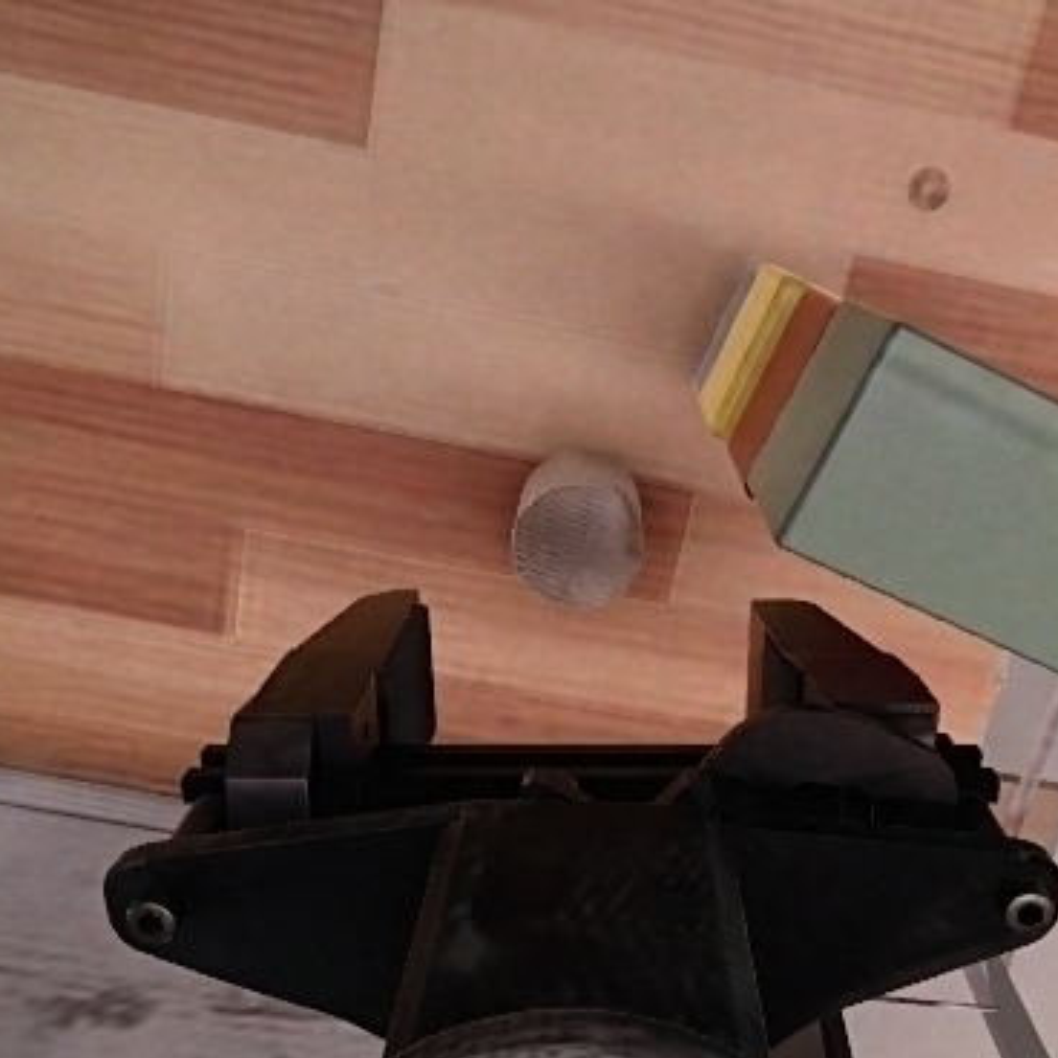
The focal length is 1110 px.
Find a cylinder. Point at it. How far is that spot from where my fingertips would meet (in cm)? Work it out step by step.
Where the fingertips would meet: pixel (590, 659), depth ≈ 18.0 cm
Cylinder: pixel (553, 521), depth ≈ 23.4 cm
Ahead = object depth - fingertip depth = 23.4 - 18.0 = 5.4 cm
Right of the fingertips ≈ -0.9 cm
Down from the fingertips ≈ -2.5 cm
Total distance = sqrt(ahead^2 + right^2 + down^2) = sqrt(5.4^2 + (-0.9)^2 + (-2.5)^2) = 6.0 cm
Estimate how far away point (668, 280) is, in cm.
24.7
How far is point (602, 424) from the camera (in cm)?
25.8
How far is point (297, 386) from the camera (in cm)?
25.4
